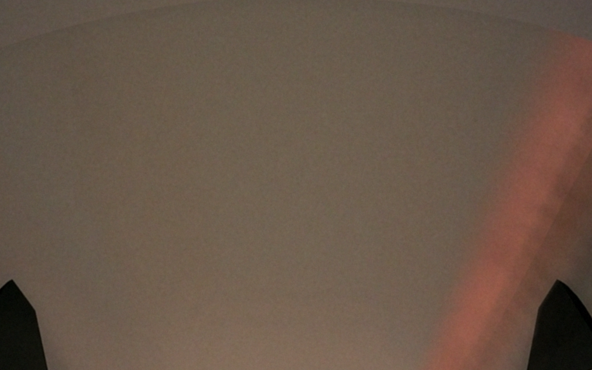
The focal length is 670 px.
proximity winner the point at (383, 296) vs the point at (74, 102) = point at (74, 102)
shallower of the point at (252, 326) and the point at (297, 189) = point at (297, 189)
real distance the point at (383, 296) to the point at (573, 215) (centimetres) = 3.3
